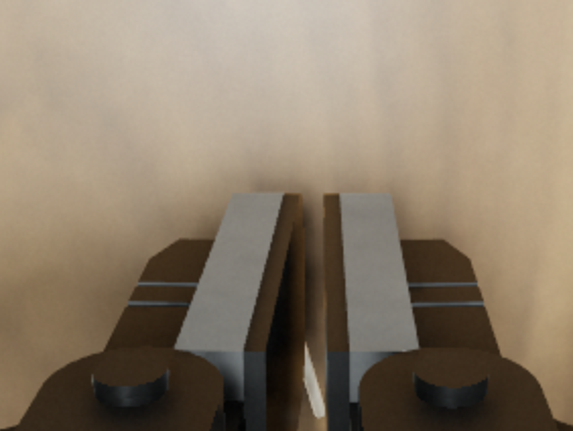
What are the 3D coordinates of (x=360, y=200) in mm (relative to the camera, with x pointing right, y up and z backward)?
(7, 1, -116)

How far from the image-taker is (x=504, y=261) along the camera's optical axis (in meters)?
0.13

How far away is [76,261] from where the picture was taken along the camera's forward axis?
0.437 feet

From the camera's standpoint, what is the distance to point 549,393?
0.447 ft

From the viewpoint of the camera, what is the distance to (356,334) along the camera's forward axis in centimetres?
8.9

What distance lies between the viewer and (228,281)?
0.10 meters

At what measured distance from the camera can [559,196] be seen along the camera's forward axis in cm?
12.8

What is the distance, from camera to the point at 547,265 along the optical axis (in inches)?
5.15

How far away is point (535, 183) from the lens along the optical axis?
12.7cm

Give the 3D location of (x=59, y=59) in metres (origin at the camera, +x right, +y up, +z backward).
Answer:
(-0.024, 0.016, -0.125)

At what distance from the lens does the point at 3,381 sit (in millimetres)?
139

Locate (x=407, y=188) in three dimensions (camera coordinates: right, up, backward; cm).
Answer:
(1.3, 0.3, -12.8)
